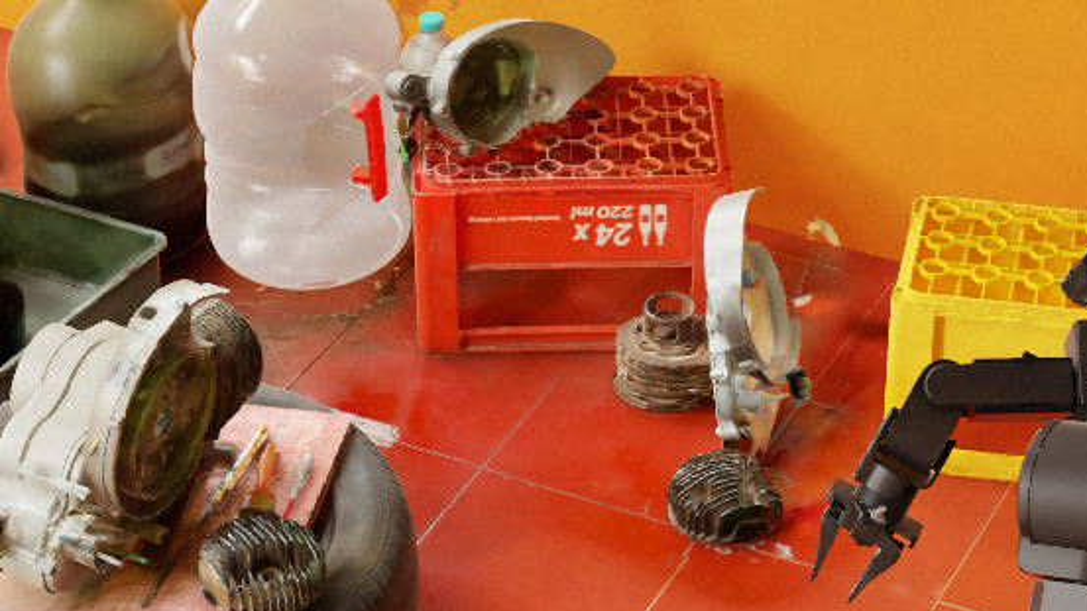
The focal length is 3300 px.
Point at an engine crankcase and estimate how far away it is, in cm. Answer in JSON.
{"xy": [67, 486], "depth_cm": 340.1}
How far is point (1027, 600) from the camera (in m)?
3.898
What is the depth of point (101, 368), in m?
3.463
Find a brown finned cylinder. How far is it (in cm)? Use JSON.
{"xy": [669, 342], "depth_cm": 415.5}
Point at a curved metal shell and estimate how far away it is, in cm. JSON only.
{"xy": [498, 59], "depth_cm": 424.6}
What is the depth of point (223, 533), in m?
3.535
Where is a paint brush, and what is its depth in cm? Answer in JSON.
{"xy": [270, 454], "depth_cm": 370.1}
